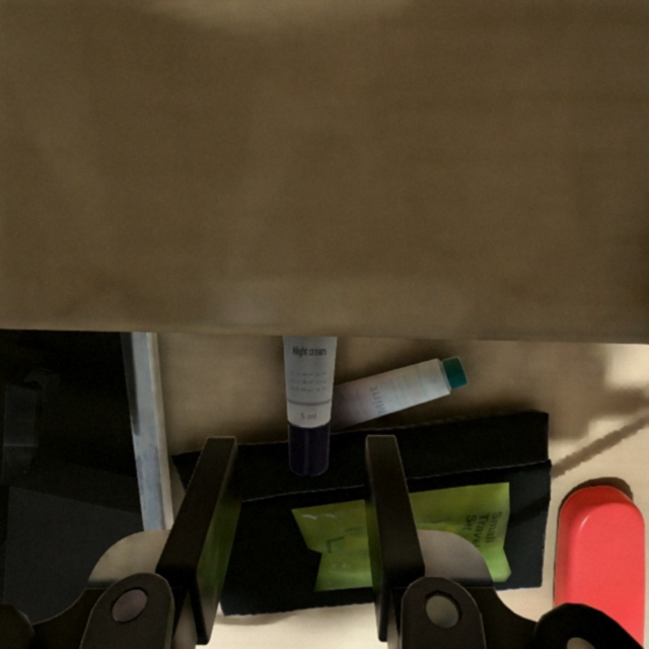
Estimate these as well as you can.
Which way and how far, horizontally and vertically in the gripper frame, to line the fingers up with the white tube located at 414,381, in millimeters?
right 42 millimetres, down 11 millimetres
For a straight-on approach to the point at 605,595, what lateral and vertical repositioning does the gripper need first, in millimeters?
right 147 millimetres, down 129 millimetres
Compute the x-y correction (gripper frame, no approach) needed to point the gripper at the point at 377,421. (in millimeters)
right 31 millimetres, down 40 millimetres
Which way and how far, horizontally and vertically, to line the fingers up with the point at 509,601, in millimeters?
right 110 millimetres, down 157 millimetres
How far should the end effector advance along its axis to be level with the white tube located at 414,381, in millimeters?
roughly 60 millimetres
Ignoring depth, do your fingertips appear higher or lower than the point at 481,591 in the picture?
higher
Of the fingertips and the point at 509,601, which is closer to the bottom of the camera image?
the point at 509,601
